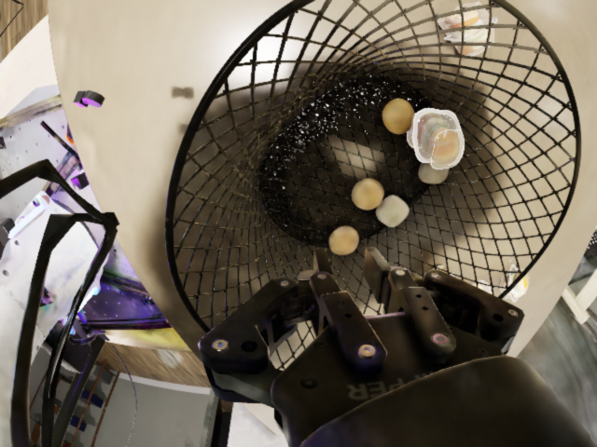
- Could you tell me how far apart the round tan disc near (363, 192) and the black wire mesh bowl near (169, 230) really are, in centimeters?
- 13.2 centimeters
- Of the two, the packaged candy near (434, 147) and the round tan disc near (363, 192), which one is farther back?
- the round tan disc
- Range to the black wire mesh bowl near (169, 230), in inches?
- 3.1 inches
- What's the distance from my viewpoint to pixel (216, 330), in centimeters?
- 8.4 centimeters
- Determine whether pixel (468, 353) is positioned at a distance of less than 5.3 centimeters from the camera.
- no
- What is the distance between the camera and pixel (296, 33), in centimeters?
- 13.0 centimeters
